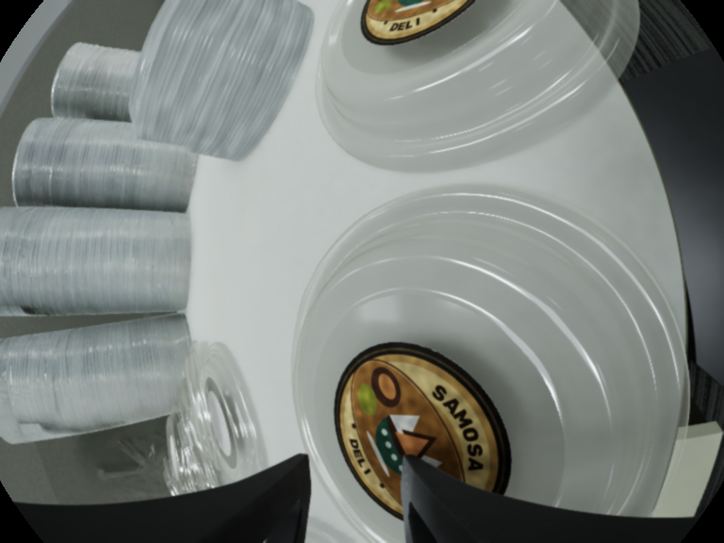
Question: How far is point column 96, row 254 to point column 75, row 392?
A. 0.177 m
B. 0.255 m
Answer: A

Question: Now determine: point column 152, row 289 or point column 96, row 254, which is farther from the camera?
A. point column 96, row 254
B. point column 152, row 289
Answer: B

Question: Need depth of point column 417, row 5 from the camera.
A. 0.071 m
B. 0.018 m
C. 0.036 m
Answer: A

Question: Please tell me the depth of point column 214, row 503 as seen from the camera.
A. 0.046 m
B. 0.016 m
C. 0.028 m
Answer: C

